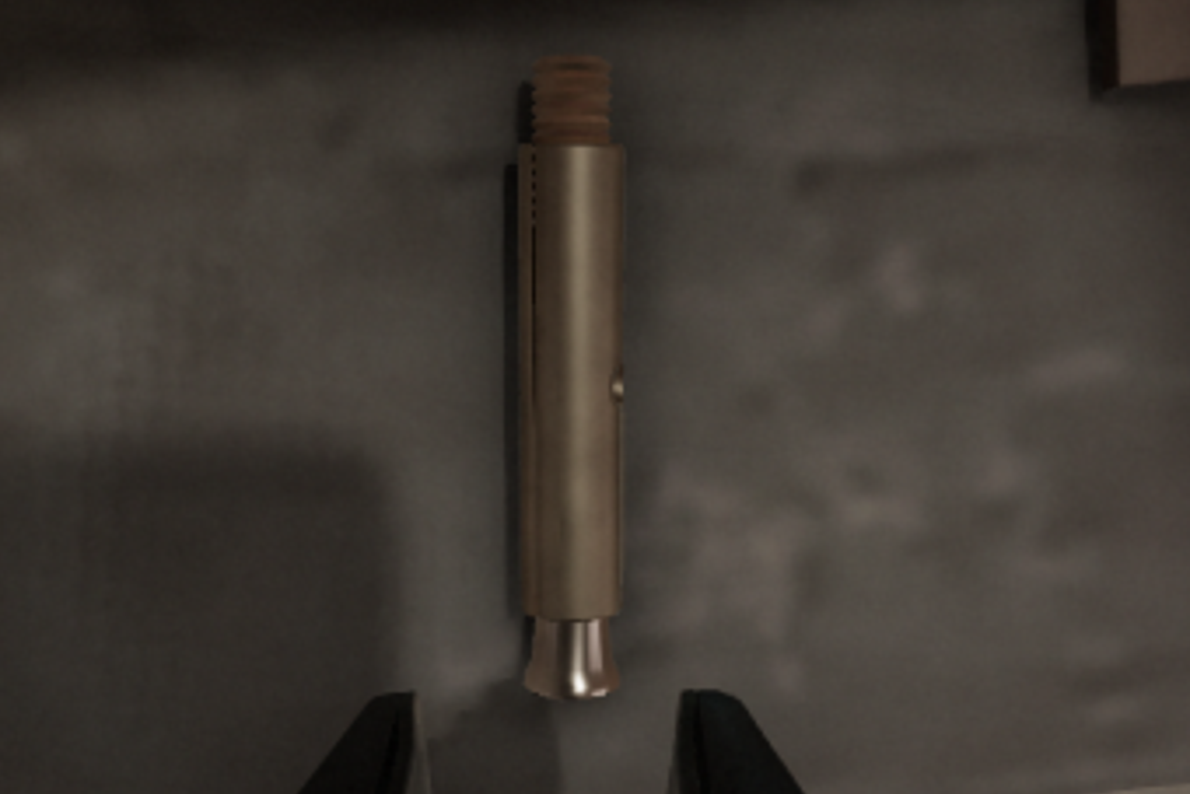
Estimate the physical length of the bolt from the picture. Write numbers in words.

fifty-nine millimetres

